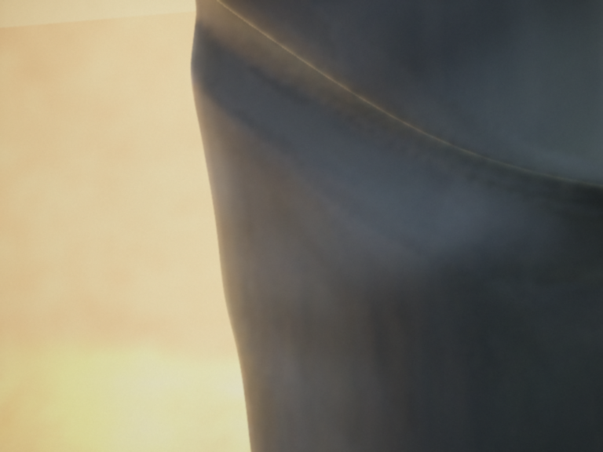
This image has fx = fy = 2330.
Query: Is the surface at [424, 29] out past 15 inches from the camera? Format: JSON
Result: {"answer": true}
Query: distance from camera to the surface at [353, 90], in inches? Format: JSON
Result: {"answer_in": 31.4}
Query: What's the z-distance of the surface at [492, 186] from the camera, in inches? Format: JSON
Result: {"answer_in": 30.7}
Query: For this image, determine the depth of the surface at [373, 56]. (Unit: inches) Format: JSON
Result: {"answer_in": 30.6}
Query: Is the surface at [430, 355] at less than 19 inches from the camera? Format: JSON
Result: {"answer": false}
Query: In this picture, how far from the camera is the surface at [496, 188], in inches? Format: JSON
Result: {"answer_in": 30.6}
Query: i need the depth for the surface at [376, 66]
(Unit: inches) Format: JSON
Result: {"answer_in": 30.6}
